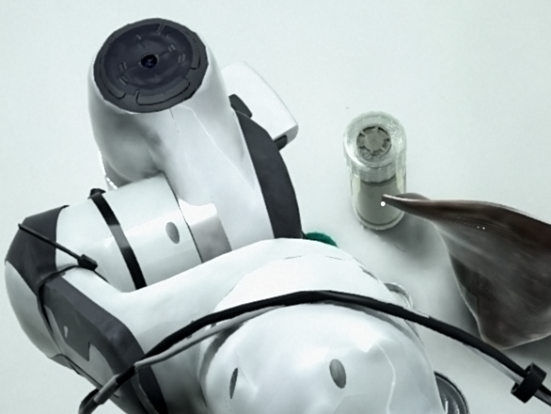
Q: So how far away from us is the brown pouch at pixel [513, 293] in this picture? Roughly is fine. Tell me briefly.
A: It's roughly 1.6 meters from the lens.
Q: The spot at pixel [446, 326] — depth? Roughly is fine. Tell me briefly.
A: It's roughly 1.0 meters from the lens.
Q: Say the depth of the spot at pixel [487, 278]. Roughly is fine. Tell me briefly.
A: It's about 1.6 meters away.
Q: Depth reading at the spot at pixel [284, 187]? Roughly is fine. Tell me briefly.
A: Maybe 1.3 meters.
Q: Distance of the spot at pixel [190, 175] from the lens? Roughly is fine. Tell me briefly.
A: 1.3 meters, roughly.
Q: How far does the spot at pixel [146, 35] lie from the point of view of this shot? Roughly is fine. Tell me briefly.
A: I'd estimate 1.3 meters.
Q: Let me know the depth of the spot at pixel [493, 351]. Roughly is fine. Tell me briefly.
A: 1.0 meters from the camera.
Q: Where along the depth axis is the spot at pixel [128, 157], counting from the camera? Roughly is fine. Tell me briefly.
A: Estimated at 1.3 meters.
